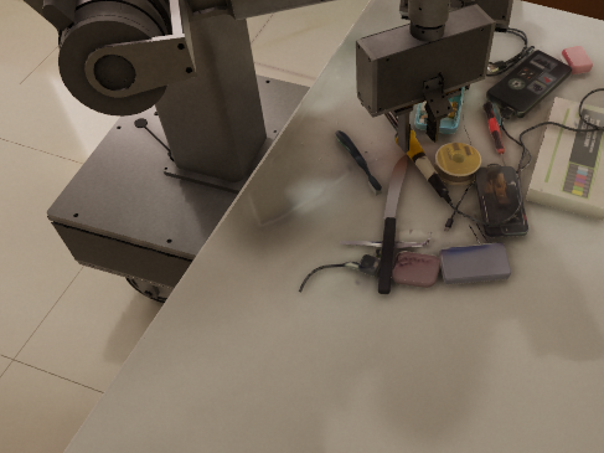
### Give me the depth of the black power bank at <546, 77>. In millimetres, please. Digits only.
1013

### Can you see whether the coiled black usb cable at <499, 65> or the white screwdriver box at <586, 185> is farther from the camera?
coiled black usb cable

### How long is the blue case, as best you can tell (millimetres)? Digits only.
87

### From this photo, how wide is the pink rounded block at <406, 274> (millimetres)? Digits only.
57

